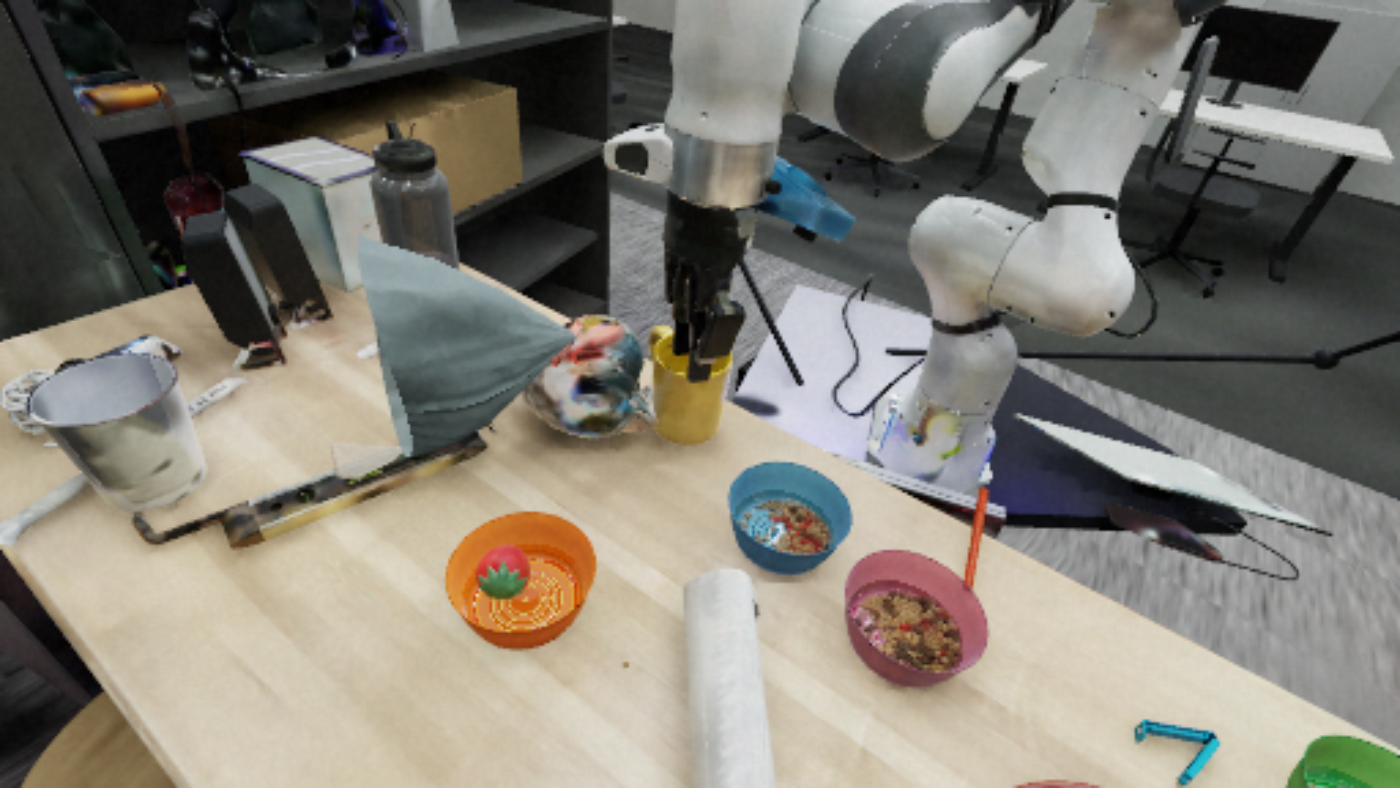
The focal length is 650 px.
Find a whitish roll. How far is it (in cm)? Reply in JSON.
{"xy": [715, 707], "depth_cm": 45.8}
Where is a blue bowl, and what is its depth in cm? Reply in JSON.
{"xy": [761, 477], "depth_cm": 67.1}
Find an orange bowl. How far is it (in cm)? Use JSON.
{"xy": [553, 559], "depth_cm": 59.7}
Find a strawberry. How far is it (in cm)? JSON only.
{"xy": [512, 573], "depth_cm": 53.8}
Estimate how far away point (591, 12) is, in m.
2.082
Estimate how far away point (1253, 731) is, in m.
0.544
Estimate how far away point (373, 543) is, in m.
0.595
